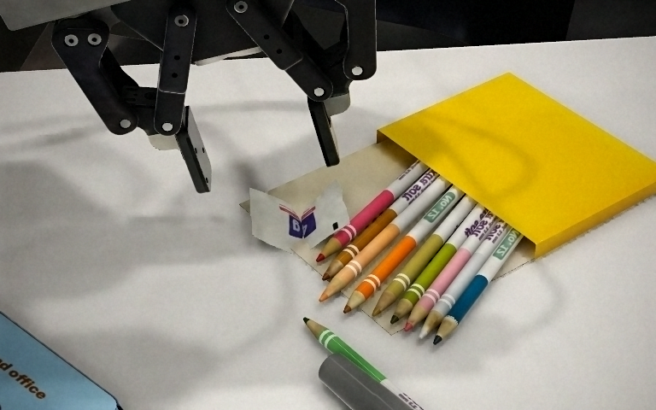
i need the depth for the olive pencil at (436, 237)
Use m. A rough figure will do. Reply in plain English. Answer: The olive pencil at (436, 237) sits about 0.64m away.
Give the depth of the point at (336, 377) relative to the camera. Use m. A rough figure will do. Reply in plain English. Answer: It's roughly 0.56m from the lens.
Taking depth into account, what's the distance between the orange pencil at (370, 284) and the olive pencil at (436, 237)? Use m. A rough figure will do. Reply in plain English. Answer: approx 0.05m
